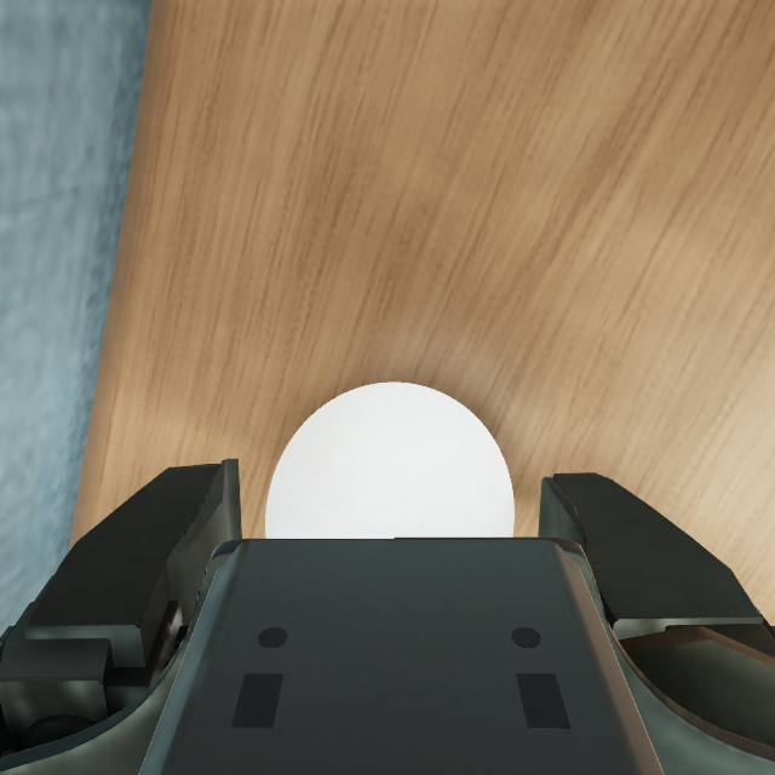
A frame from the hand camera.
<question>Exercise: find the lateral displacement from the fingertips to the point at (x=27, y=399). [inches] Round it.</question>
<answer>left by 3 inches</answer>
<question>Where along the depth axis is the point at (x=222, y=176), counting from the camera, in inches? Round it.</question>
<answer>~5 inches</answer>
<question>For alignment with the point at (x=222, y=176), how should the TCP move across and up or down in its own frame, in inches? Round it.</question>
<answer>left by 1 inch / up by 2 inches</answer>
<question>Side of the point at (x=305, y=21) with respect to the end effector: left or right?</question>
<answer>left</answer>
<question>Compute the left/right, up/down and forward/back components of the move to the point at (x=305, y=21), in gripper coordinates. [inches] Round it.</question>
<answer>left by 1 inch, up by 3 inches and forward by 1 inch</answer>
